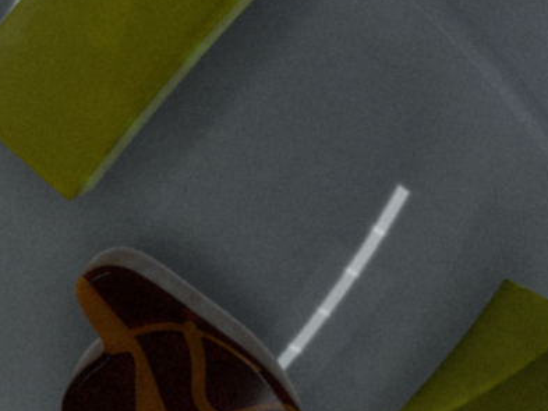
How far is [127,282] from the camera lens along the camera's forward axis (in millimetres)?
62

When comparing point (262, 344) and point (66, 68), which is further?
point (262, 344)

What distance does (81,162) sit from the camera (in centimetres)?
5.6

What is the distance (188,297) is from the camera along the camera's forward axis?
6.8 centimetres

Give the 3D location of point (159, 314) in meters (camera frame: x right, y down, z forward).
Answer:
(-0.018, 0.018, 0.064)

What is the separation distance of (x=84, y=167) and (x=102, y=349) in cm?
3.3

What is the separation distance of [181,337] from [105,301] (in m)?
0.014

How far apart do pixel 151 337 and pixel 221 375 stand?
0.047 feet

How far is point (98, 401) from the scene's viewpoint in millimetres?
65

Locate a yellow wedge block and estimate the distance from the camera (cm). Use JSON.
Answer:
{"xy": [522, 328], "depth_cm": 7.9}

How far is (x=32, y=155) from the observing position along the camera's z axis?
5.4 cm

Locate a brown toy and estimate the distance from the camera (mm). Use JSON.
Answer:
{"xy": [187, 381], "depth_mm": 67}

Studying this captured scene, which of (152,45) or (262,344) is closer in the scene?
(152,45)

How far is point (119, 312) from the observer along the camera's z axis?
0.206 feet

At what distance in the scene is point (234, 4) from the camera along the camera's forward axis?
0.187ft

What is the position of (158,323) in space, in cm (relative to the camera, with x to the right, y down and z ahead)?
(-1.9, 2.0, 6.4)

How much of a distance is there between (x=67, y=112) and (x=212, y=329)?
4.3cm

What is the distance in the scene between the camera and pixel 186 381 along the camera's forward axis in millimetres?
67
